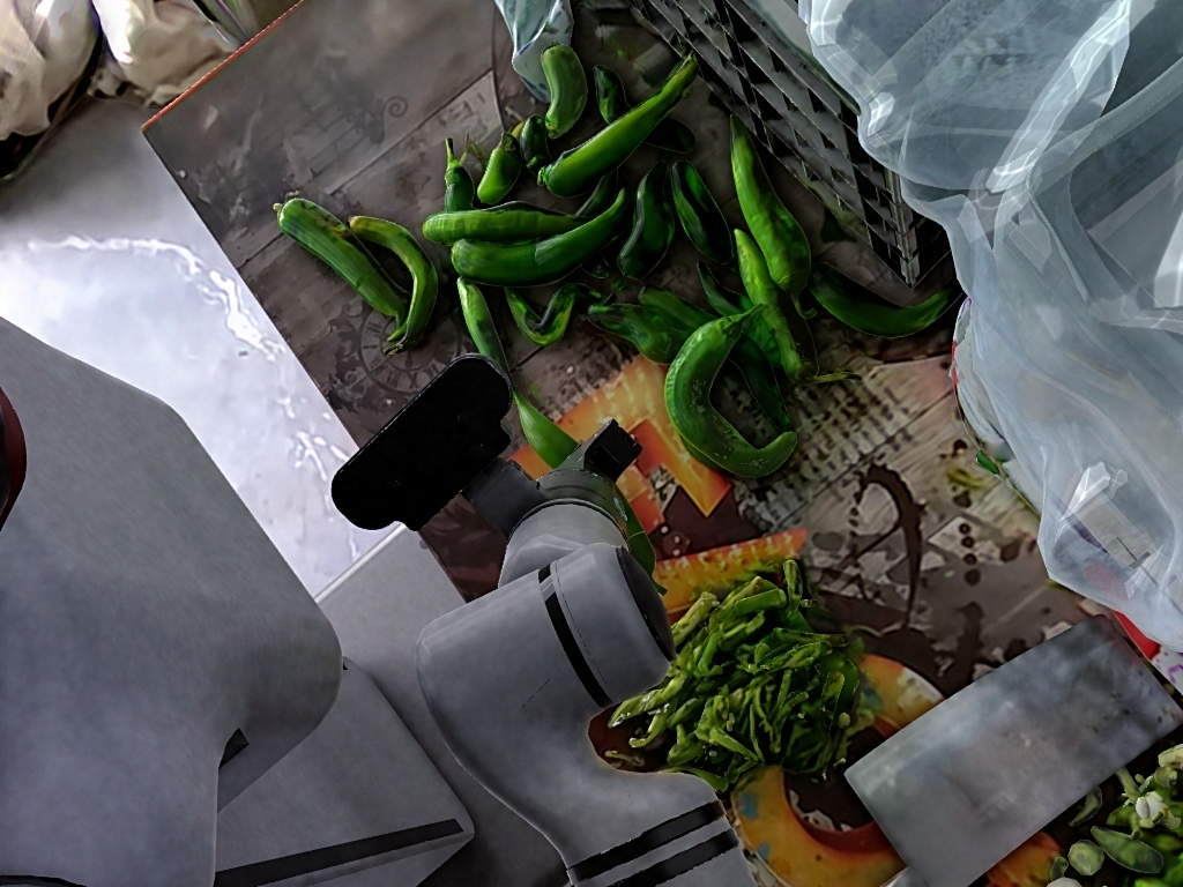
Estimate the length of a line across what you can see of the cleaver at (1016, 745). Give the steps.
Physical size ≈ 18.0 cm
Opposite edges: (889, 841), (1137, 655)
Size in pixels = √((1137 − 889)² + (841 − 655)²) = 310 px
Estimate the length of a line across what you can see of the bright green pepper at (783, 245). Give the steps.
Physical size ≈ 14.4 cm
Opposite edges: (730, 126), (814, 315)
Size in pixels = √((814 − 730)² + (315 − 126)²) = 207 px
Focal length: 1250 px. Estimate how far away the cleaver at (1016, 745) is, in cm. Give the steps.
Depth = focal length × physical size / size in pixels = 1250 × 18.0 / 310 = 72.6 cm
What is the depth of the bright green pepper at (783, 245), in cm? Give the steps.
Depth = focal length × physical size / size in pixels = 1250 × 14.4 / 207 = 87.0 cm
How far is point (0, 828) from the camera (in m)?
0.34
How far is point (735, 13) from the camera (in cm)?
63.9
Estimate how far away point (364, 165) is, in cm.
89.8
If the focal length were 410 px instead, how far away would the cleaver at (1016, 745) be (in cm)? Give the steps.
Depth = focal length × physical size / size in pixels = 410 × 18.0 / 310 = 23.8 cm
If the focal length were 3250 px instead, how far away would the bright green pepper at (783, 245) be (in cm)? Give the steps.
Depth = focal length × physical size / size in pixels = 3250 × 14.4 / 207 = 226.1 cm
